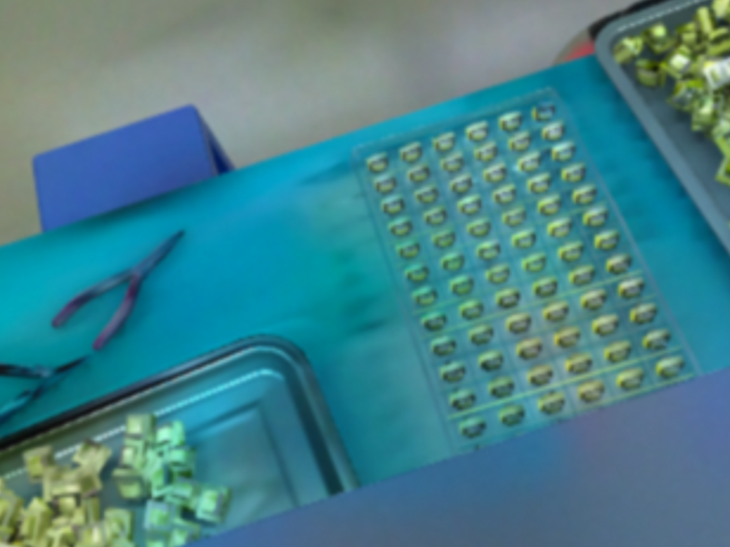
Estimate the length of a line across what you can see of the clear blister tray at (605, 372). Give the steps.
Actual size: about 19.9 cm
Edge pixels: (396, 306), (627, 227)
Size in pixels = sqrt((627 - 396)^2 + (306 - 227)^2) = 244 px
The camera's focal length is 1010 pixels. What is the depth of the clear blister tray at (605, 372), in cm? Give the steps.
Distance from the camera = focal length * actual size / size in pixels = 1010 * 19.9 / 244 = 82.4 cm
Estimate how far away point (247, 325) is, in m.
0.845
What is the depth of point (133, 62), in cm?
202.2
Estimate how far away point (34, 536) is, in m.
0.735
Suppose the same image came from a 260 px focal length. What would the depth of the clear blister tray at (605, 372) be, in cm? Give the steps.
Distance from the camera = focal length * actual size / size in pixels = 260 * 19.9 / 244 = 21.2 cm
